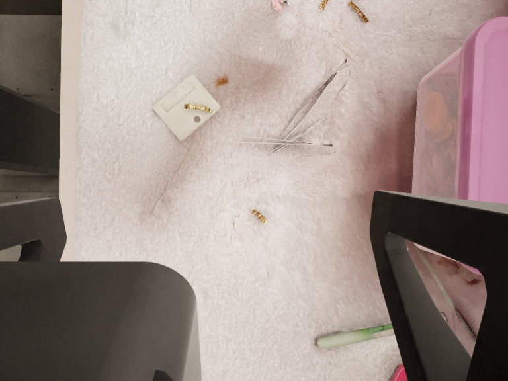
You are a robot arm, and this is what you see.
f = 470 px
Seen from the gripper's frame, the fingertips reach the green tube near [372, 335] by moving 116 millimetres right, 226 millimetres down and 204 millimetres forward.
The alignment correction needed for the point at [473, 291] in the gripper frame is 212 millimetres right and 199 millimetres down.
The scene depth at the white earring card near [172, 105] is 423 millimetres.
Measured from the camera, the point at [258, 280] is 424 millimetres away.
